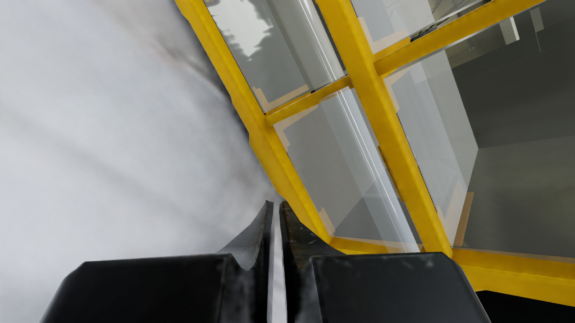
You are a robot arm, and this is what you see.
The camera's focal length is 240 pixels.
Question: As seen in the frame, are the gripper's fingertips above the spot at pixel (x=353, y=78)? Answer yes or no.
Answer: No.

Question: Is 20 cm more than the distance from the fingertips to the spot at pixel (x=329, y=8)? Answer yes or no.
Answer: yes

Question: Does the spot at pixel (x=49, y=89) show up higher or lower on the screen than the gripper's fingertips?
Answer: The spot at pixel (x=49, y=89) is higher in the shot.

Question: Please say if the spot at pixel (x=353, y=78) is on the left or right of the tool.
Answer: right

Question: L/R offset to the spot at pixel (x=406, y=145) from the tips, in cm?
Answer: That's 7.1 cm to the right.

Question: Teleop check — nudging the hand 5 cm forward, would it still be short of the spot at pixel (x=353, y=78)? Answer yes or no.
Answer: no

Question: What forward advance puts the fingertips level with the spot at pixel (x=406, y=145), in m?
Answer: 0.010 m more.

